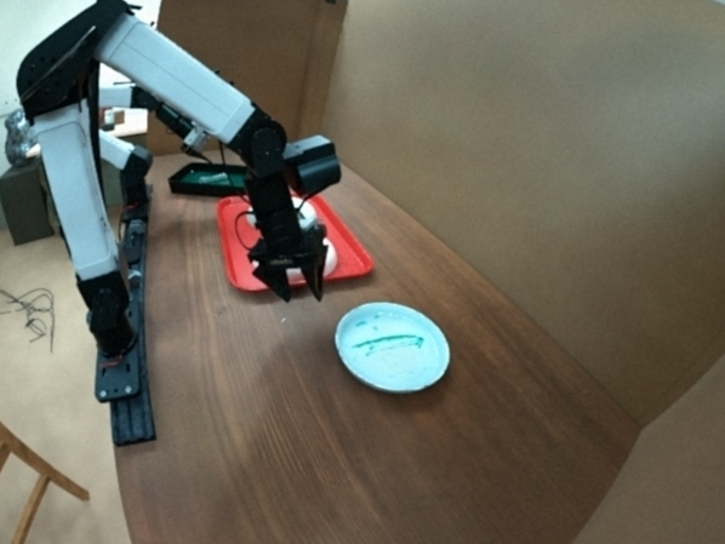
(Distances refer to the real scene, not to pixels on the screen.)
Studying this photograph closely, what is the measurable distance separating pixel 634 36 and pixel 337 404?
810 mm

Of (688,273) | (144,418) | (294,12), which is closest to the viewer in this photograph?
(144,418)

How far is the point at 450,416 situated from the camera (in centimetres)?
42.9

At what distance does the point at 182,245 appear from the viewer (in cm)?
64.6

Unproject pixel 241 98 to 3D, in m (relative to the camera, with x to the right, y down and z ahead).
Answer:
(-0.127, -0.181, 0.288)

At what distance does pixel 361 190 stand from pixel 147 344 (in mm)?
822

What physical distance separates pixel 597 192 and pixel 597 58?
26.9 centimetres

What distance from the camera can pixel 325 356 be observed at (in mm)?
485

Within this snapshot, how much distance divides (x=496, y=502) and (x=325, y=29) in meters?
1.590

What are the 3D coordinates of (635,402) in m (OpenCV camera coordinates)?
(0.532, 0.256, 0.431)

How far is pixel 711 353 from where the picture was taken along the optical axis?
0.300m

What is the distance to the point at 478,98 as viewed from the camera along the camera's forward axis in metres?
0.671

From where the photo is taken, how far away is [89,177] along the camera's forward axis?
0.239m

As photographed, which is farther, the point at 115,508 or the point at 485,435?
the point at 115,508

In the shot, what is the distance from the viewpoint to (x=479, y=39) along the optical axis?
2.023 feet

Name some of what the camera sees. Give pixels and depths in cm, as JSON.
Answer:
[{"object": "pale blue dirty plate", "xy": [390, 358], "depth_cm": 49.7}]

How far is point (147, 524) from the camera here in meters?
0.223

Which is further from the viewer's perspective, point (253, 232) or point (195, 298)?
point (253, 232)
